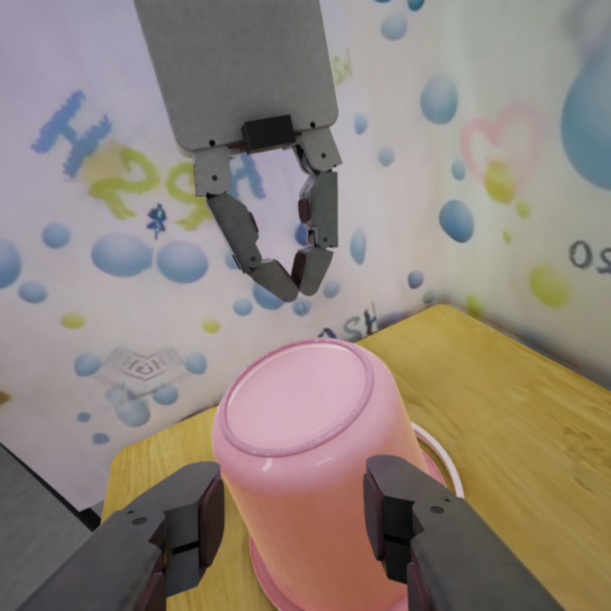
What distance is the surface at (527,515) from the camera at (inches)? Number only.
12.7

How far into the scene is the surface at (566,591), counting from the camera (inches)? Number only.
10.7

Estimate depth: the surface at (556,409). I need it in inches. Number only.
15.8

